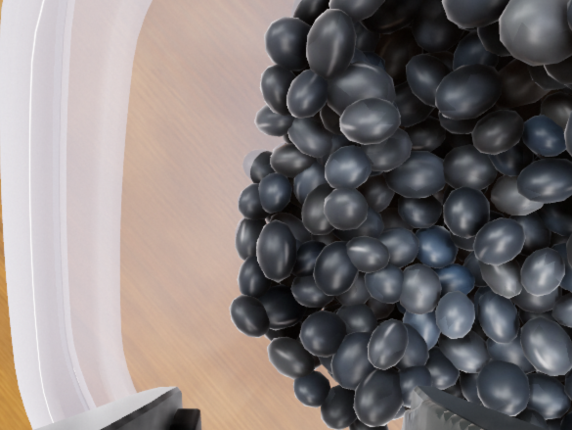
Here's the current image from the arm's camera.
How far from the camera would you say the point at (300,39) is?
91 mm.
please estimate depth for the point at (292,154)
103 mm.
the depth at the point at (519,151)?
91 mm.
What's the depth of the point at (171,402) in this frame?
78 mm.
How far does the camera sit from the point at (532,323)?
97 mm.
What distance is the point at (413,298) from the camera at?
103 mm.
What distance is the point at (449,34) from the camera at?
89 mm.
